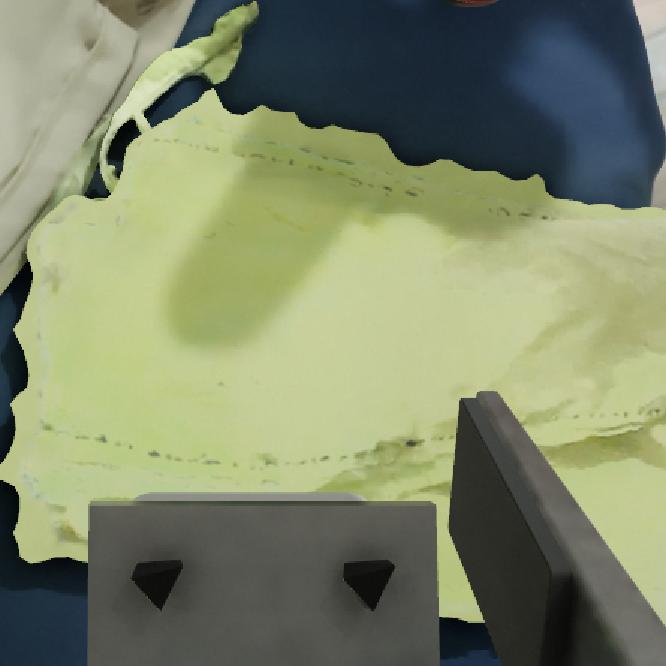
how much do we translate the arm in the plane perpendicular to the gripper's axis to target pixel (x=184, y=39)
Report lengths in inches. Shift it 0.2 inches left and 1.0 inches up.
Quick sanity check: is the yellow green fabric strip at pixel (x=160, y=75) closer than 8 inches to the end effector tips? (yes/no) no
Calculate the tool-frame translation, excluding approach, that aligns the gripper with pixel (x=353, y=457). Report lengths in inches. It's 2.6 inches right and 5.3 inches down in the gripper's frame.
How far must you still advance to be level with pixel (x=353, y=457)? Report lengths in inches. Approx. 9.0 inches.
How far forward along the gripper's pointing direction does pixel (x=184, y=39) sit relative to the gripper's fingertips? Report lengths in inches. It's 13.6 inches.
